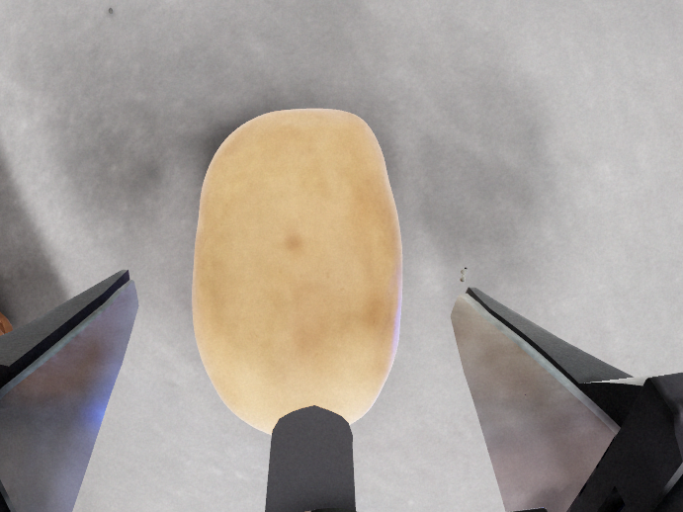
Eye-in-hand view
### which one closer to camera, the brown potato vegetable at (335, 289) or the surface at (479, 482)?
The brown potato vegetable at (335, 289)

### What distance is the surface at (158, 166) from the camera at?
6.6 inches

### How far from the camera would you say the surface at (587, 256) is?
6.6 inches

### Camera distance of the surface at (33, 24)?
6.3 inches

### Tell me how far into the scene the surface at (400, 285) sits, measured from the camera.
5.3 inches

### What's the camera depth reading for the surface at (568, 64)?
6.2 inches

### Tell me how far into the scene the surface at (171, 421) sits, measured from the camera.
7.2 inches

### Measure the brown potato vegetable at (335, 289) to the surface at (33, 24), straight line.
6.2 inches

